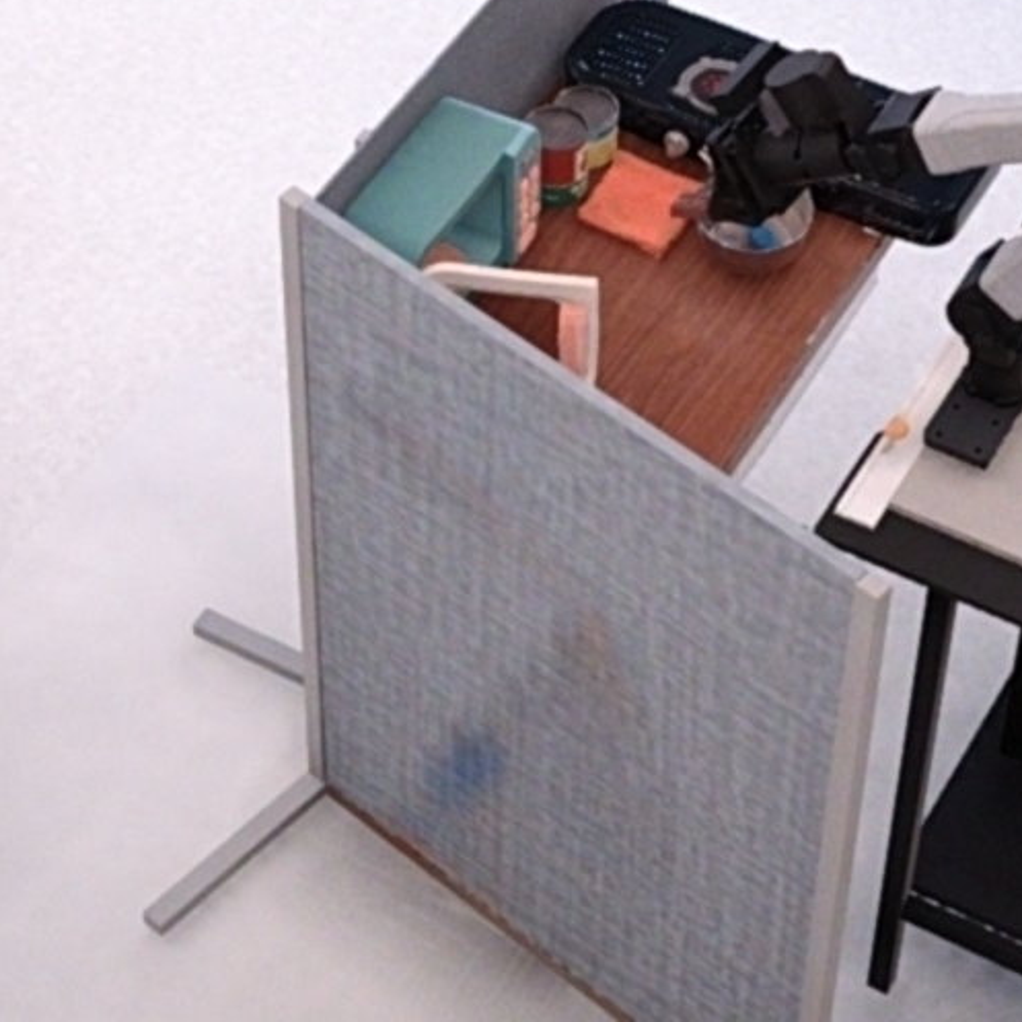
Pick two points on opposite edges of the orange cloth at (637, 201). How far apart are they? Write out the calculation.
Real size ≈ 10.2 cm
Opposite edges: (598, 183), (686, 224)
Apparent size = √((686 − 598)² + (224 − 183)²) = 97 px
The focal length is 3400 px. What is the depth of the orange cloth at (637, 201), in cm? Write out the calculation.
Depth = focal length × real size / apparent size = 3400 × 10.2 / 97 = 357.5 cm
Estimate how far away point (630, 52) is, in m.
3.520
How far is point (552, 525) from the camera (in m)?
3.129
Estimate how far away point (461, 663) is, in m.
3.395
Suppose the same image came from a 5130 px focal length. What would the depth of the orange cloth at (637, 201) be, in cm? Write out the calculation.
Depth = focal length × real size / apparent size = 5130 × 10.2 / 97 = 539.4 cm
